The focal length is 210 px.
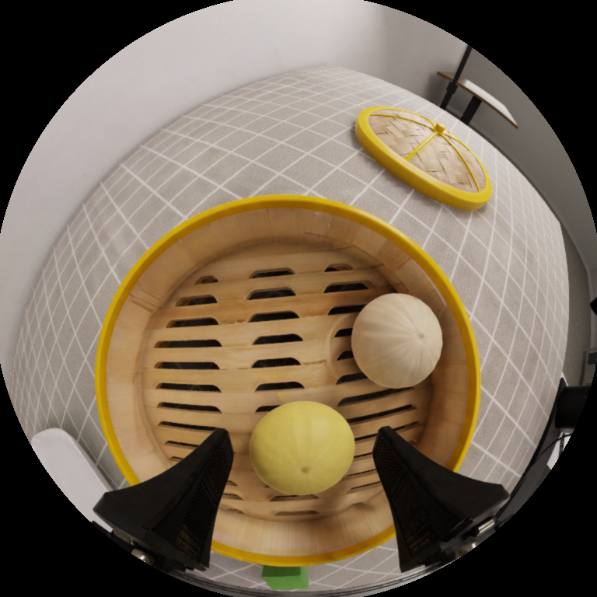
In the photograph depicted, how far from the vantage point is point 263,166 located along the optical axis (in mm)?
190

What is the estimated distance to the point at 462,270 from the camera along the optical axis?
0.161 m

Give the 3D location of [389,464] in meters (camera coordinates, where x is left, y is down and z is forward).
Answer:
(-0.041, 0.075, 0.068)

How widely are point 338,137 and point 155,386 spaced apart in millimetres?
317

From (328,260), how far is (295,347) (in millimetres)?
59

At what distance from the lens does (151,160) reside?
0.676 ft

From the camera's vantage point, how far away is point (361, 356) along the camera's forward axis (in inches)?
3.83

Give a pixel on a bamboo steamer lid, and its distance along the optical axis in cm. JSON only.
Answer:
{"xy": [403, 136], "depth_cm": 17.6}

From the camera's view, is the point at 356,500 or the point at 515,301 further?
the point at 515,301

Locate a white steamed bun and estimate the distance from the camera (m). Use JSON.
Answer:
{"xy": [410, 347], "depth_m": 0.082}

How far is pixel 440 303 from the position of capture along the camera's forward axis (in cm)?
9.8

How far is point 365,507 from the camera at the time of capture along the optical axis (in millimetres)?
85

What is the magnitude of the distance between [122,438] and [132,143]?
42.0 centimetres

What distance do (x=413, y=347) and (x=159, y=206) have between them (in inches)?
10.09

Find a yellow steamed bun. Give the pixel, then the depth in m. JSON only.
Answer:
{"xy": [316, 443], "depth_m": 0.074}

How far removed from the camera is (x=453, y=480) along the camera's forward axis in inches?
1.49

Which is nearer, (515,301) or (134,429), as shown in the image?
(134,429)

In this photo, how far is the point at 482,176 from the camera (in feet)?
0.583

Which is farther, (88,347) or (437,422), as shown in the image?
(88,347)

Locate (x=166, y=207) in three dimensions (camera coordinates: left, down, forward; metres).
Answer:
(0.140, -0.096, 0.179)
